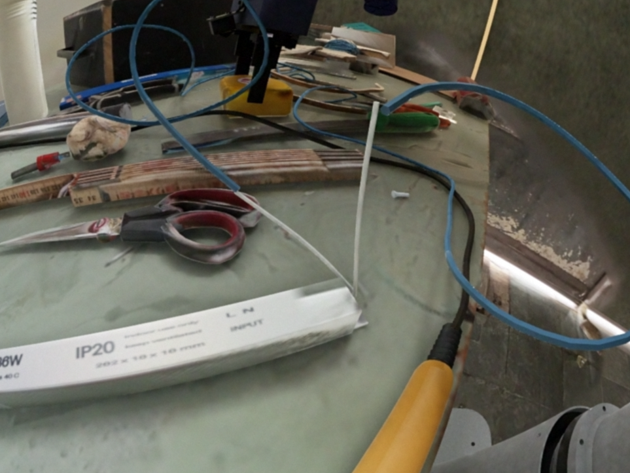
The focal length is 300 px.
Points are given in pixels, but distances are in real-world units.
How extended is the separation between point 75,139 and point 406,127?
0.332 meters

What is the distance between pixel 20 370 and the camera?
0.202ft

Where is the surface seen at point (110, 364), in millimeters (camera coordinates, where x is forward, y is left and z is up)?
(76, 67, -41)

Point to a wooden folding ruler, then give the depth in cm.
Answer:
(148, 181), 16.6 cm

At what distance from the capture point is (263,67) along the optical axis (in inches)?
7.54

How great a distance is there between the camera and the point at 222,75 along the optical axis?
41.4 cm

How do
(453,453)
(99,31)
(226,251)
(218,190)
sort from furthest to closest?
(453,453) → (99,31) → (218,190) → (226,251)

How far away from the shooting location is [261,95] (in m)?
0.274

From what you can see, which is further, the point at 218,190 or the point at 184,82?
the point at 184,82

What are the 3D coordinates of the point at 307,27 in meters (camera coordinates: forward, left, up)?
(0.215, 0.006, 0.179)

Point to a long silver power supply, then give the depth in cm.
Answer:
[312, 323], 10.3 cm

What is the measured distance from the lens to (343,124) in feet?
0.959

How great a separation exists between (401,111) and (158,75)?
14.28 inches

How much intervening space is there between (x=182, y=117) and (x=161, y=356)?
15.8 centimetres

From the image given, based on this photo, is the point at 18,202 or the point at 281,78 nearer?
the point at 18,202

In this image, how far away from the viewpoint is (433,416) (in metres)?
0.079

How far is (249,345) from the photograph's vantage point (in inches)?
3.65

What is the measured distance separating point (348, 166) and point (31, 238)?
0.712 ft

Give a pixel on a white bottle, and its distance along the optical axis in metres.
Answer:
[19,92], 0.216 metres

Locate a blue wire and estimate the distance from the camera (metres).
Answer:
[617, 339], 0.046 metres

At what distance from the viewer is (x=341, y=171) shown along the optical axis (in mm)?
214
